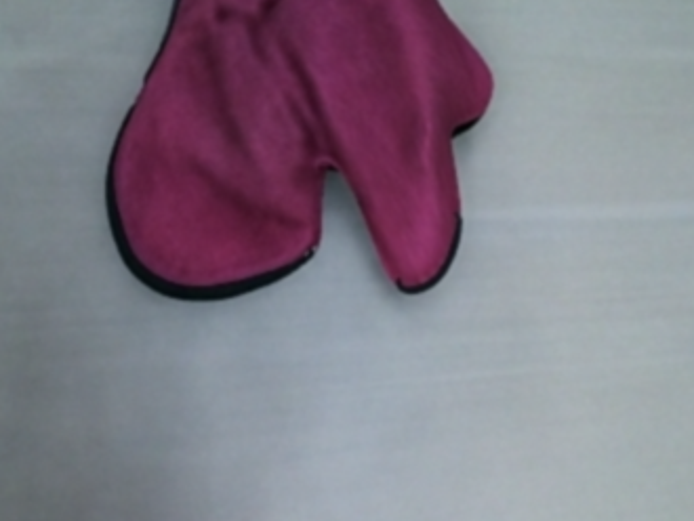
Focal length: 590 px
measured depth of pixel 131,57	29.0 centimeters
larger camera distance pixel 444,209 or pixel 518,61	Pixel 518,61
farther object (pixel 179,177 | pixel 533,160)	Pixel 533,160
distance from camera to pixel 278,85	23.4 centimeters
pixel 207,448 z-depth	24.8 centimeters
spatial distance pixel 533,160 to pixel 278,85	14.3 centimeters
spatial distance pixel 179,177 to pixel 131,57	7.5 centimeters
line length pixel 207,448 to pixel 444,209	14.1 centimeters
